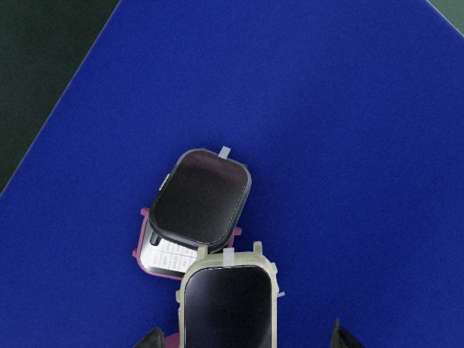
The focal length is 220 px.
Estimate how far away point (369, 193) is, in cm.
14.4
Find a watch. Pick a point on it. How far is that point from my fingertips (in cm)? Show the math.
Where the fingertips would meet: pixel (249, 338), depth ~ 8.9 cm
Watch: pixel (212, 316), depth ~ 8.8 cm
Ahead = object depth - fingertip depth = 8.8 - 8.9 = -0.1 cm
Right of the fingertips ~ -1.5 cm
Down from the fingertips ~ -0.9 cm
Straight-line distance = sqrt(ahead**2 + right**2 + down**2) = sqrt((-0.1)**2 + (-1.5)**2 + (-0.9)**2) = 1.8 cm
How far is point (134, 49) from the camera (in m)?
0.120
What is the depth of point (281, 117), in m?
0.132
